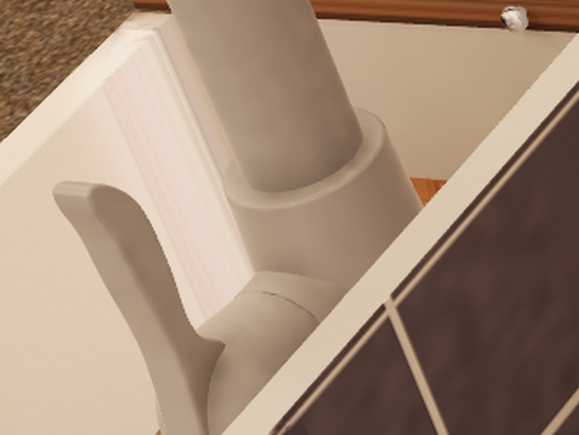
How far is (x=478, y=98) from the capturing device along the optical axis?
955 millimetres

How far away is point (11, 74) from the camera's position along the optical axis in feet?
7.158

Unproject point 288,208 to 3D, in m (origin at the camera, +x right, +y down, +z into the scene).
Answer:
(0.000, -0.002, 0.728)

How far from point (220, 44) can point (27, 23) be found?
1525mm

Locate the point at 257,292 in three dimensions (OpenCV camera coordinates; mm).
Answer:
(-6, 15, 735)

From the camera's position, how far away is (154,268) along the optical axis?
70.2cm

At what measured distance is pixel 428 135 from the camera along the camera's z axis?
975 millimetres

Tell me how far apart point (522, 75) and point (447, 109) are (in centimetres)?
3.1

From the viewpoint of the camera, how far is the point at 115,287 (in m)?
0.704

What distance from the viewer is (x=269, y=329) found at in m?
0.724

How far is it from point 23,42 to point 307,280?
4.884ft

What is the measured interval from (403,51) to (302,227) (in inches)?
9.32

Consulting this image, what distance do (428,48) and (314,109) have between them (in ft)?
0.765

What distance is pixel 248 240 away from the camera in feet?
2.428

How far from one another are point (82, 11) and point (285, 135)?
1.502 meters

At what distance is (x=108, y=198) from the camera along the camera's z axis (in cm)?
69.1

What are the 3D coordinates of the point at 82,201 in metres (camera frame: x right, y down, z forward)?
(-0.038, -0.003, 0.689)

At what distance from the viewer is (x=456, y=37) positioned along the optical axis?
0.945m
